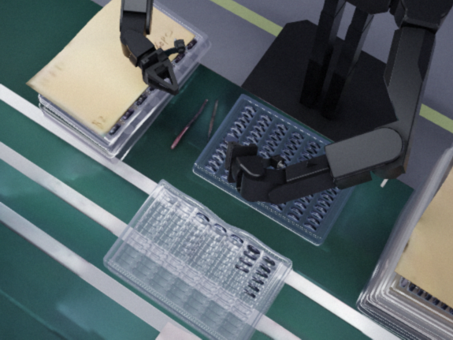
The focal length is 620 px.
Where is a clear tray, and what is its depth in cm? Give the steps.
Position in the image: (180, 258)
Opposite edges: (130, 221), (265, 309)
Span in pixels = sqrt((265 - 130)^2 + (309 - 221)^2) = 161 px
Real span ≈ 42.2 cm
Distance from the camera = focal length * real span / span in pixels = 620 * 42.2 / 161 = 162.5 cm
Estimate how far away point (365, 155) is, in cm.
133.9
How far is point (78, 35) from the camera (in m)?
1.733
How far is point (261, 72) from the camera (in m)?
2.487
